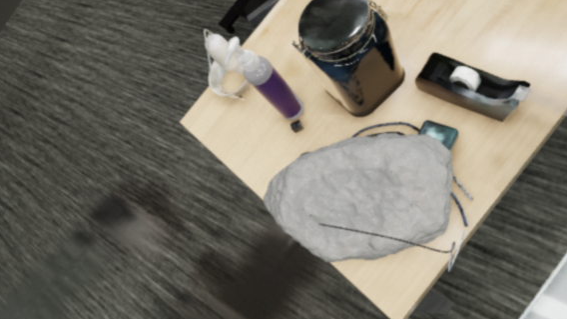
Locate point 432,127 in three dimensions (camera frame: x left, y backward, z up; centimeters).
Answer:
(-22.6, -59.3, 4.8)

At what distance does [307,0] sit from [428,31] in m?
0.27

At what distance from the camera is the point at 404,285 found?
22.08 inches

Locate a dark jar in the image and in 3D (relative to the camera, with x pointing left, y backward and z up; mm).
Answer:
(329, 38), at (-64, -542, 167)

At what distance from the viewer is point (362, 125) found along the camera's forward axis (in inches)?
26.57

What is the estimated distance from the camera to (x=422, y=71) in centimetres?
61.1

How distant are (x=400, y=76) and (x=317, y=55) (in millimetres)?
174

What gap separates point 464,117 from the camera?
604mm

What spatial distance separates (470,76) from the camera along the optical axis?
1.854 ft

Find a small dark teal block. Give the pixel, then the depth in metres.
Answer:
[434,130], 0.590 metres

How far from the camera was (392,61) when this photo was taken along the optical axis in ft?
2.00

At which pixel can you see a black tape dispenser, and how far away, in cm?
(462,80), 57.0 cm

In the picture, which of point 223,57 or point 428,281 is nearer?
point 428,281

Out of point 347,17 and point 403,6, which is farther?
point 403,6

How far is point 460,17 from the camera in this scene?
0.66 metres

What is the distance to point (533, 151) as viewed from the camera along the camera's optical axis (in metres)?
0.55

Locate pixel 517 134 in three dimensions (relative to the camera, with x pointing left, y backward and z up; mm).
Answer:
(-339, -563, 36)

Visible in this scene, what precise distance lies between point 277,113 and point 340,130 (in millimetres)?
139

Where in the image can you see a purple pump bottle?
(259, 79)

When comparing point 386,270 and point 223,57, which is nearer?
point 386,270

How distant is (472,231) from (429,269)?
0.08 metres
